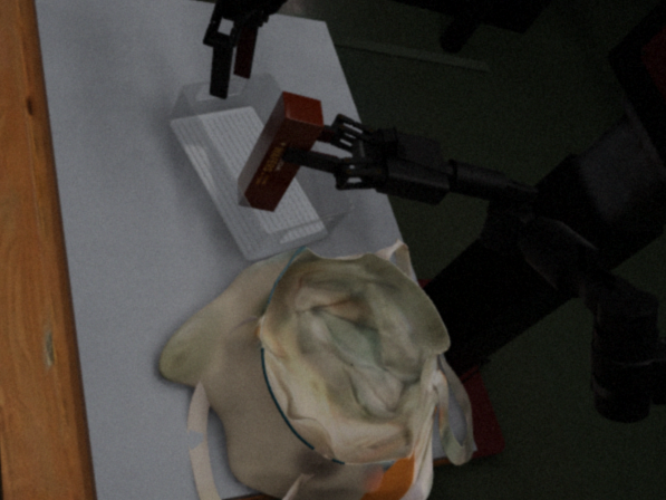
From the camera's point of view, is the long brown box near (266, 184) or the cream cloth bag near (377, 460) farther away? Return JSON.

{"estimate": "long brown box"}

What distance separates pixel (370, 174) from the camera? (Unit: inches) Return JSON.

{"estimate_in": 39.9}

Looking at this photo, what's the depth of pixel (606, 465)? (Unit: inches) Return JSON.

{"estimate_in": 79.5}

Which one is farther, camera-wise: pixel (146, 44) or pixel (140, 219)? Return JSON.

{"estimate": "pixel (146, 44)"}

How far from the camera would you say pixel (132, 127) is? (Unit: inches) Return JSON.

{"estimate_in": 42.5}

In this image, which is closer: pixel (146, 166) or pixel (276, 76)? Return JSON.

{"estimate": "pixel (146, 166)"}

